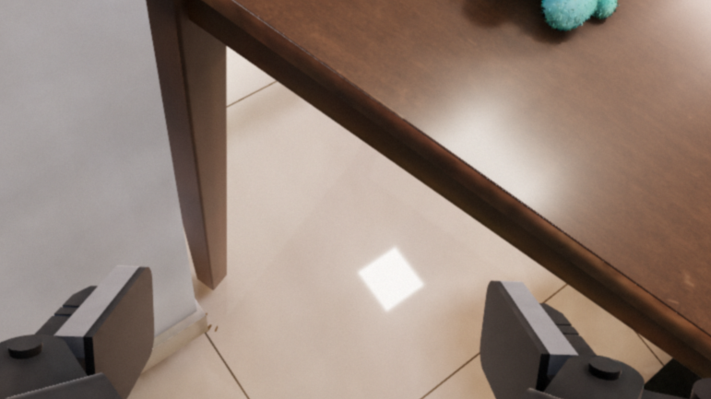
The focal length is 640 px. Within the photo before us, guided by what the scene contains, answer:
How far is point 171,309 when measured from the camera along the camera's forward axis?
0.802 meters

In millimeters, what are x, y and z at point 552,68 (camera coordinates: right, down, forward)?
(106, -70, 352)

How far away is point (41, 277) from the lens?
49.8 centimetres

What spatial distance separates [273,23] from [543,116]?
0.147 m

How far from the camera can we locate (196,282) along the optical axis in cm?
101.1

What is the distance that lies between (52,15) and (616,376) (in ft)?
0.924

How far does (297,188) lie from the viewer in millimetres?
1110

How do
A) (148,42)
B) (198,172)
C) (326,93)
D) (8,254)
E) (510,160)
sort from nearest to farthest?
(510,160) < (148,42) < (326,93) < (8,254) < (198,172)

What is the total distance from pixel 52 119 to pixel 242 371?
693mm

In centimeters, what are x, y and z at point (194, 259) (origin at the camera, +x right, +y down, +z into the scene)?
(-23.2, 8.6, 91.0)

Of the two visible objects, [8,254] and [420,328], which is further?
[420,328]

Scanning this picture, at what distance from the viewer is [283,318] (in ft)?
3.327

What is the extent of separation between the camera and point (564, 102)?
34.4 centimetres

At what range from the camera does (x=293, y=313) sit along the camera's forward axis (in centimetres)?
102.0

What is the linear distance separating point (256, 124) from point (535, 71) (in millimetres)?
844

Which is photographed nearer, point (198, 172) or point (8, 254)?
point (8, 254)

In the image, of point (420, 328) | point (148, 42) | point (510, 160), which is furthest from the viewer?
point (420, 328)

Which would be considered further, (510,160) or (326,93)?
(326,93)

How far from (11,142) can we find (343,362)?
2.430 ft

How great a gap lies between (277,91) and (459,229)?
0.415 m

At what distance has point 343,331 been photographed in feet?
3.359

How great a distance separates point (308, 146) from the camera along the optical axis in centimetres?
114.6

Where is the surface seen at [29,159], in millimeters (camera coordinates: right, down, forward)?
(-188, -23, 365)
